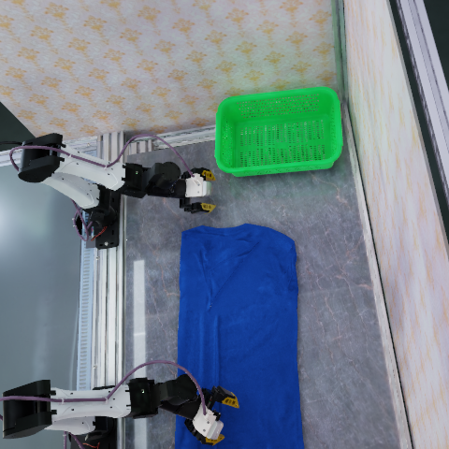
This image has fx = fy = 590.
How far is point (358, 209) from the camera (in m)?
1.685
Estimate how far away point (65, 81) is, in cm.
168.9
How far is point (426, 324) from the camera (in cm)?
90.6
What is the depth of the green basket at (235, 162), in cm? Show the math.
True span ≈ 37.3 cm
Opposite edges: (215, 137), (341, 126)
Apparent span = √((341 − 215)² + (137 − 126)²) = 126 px
Depth = focal length × true span ÷ apparent span = 590 × 37.3 ÷ 126 = 174.7 cm
